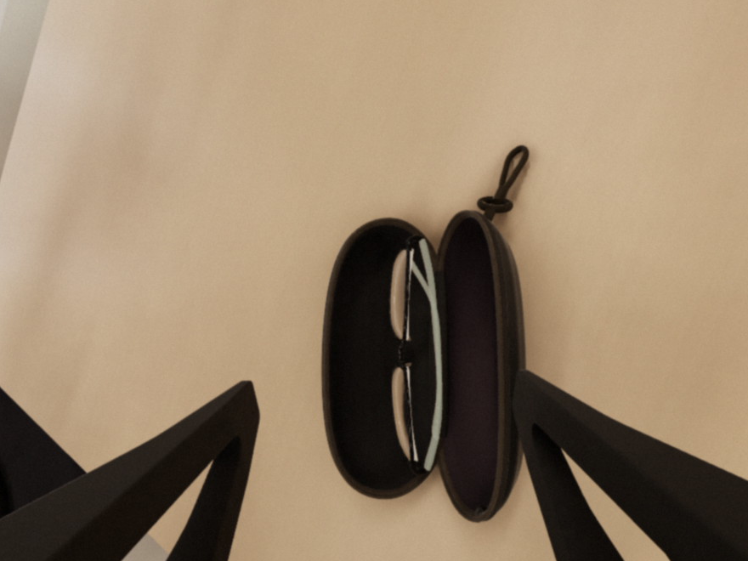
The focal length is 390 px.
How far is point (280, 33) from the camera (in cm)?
32.7
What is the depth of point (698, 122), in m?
0.208
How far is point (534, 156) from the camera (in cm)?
24.0
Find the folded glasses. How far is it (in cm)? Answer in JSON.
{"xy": [400, 306], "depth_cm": 23.2}
